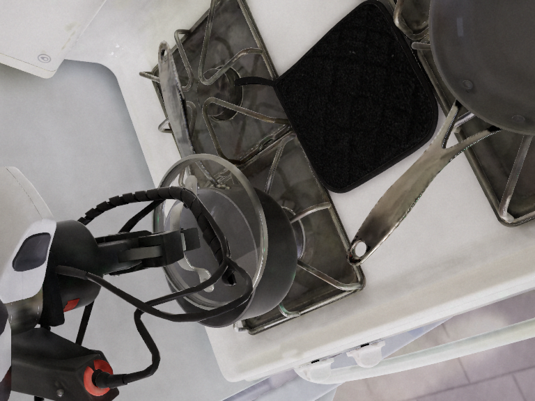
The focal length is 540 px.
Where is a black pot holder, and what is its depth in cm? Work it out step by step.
Location: (340, 81)
Edges: (311, 47), (385, 170)
Span in pixels = sqrt((385 - 311)^2 + (170 - 47)^2) = 144 px
Actual span ≈ 17.6 cm
Depth = focal length * actual span / span in pixels = 540 * 17.6 / 144 = 66.0 cm
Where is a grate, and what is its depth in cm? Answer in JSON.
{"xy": [510, 188], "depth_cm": 48.7}
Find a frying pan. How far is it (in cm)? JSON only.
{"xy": [504, 65], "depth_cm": 48.0}
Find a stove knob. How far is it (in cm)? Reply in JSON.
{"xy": [315, 372], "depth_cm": 75.9}
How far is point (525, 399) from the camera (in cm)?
140.2
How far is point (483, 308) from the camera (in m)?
1.46
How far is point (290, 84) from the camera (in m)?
0.67
